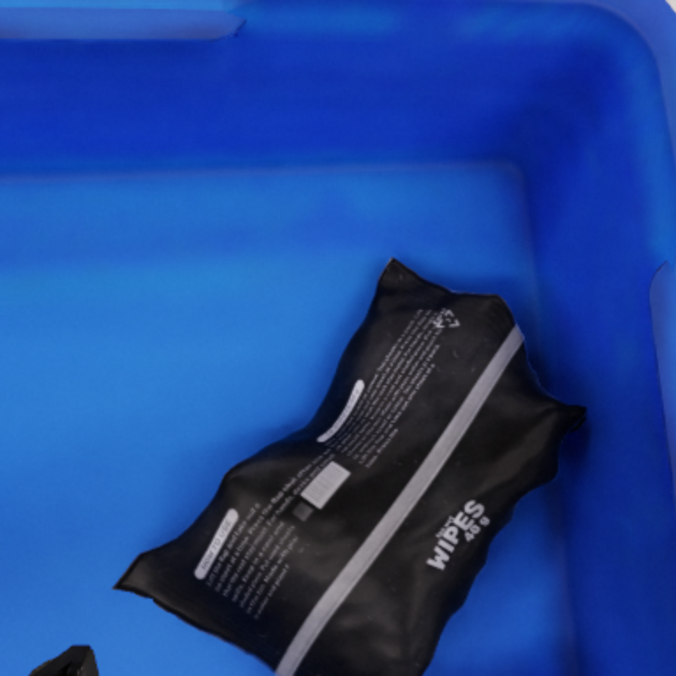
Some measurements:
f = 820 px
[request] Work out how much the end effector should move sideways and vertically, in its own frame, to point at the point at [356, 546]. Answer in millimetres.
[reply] left: 12 millimetres / down: 51 millimetres
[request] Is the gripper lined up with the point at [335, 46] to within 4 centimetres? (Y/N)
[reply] N
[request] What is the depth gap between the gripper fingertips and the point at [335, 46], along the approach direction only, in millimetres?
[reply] 132 millimetres
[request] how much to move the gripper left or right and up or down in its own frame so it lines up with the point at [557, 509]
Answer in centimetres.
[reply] right: 5.3 centimetres / down: 6.6 centimetres
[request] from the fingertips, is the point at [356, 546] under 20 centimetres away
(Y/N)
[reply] Y
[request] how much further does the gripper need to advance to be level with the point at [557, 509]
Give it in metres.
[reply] 0.110 metres
